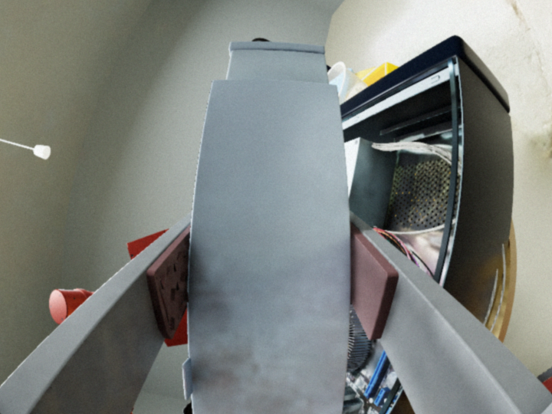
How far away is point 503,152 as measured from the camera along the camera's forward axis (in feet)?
0.42

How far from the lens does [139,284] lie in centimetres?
4.2

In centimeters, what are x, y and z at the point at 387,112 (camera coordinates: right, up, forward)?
(11.9, 10.1, 22.9)

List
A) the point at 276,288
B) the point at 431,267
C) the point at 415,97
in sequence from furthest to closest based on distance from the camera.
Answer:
1. the point at 431,267
2. the point at 415,97
3. the point at 276,288

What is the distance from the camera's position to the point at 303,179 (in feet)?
0.23

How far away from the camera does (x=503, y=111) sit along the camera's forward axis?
5.28 inches

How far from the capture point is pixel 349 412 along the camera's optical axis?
0.671 ft

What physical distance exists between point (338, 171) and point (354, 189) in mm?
218

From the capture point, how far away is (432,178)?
231 mm

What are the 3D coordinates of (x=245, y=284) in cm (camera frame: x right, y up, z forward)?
(-0.8, -2.1, 6.4)

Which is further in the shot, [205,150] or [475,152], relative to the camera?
[475,152]

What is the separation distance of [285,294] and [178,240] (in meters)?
0.03

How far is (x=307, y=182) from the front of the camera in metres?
0.07

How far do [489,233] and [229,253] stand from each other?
0.546 ft

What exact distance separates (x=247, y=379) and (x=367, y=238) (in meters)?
0.05

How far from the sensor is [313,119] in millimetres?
77

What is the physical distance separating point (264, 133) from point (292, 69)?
0.03m

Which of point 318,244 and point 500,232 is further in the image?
point 500,232

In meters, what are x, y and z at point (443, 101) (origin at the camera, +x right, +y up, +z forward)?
(0.152, 0.096, 0.172)

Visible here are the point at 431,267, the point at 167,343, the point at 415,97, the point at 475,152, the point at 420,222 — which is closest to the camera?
the point at 475,152

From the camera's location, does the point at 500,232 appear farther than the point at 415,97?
No

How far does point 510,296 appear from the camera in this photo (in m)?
0.12
